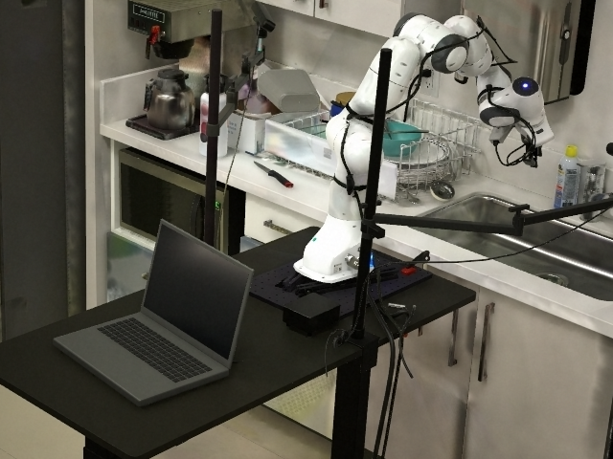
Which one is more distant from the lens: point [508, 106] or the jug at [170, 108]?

jug at [170, 108]

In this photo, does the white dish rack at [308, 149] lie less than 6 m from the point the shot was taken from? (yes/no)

Yes

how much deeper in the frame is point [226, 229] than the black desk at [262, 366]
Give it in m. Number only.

1.3

